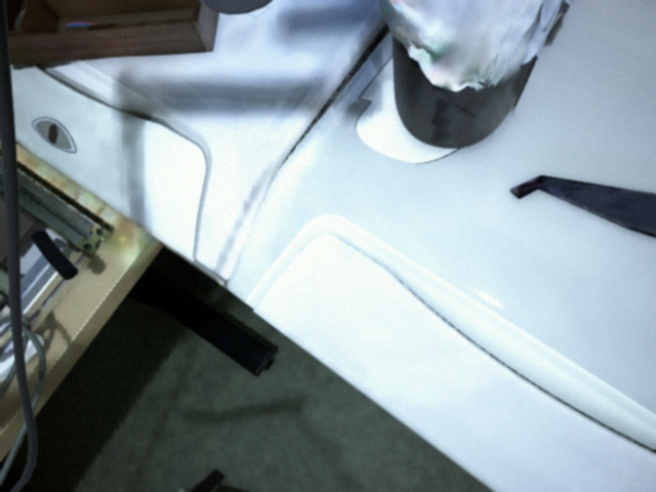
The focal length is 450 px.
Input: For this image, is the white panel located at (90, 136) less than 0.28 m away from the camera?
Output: Nope.
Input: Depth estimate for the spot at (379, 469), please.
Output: 1.238 m.
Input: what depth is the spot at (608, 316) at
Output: 0.406 m.
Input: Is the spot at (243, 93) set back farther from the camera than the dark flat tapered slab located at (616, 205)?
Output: Yep.
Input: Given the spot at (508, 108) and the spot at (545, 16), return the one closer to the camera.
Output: The spot at (545, 16).
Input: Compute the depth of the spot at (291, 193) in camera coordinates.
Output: 0.505 m.
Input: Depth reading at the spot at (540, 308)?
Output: 0.417 m.
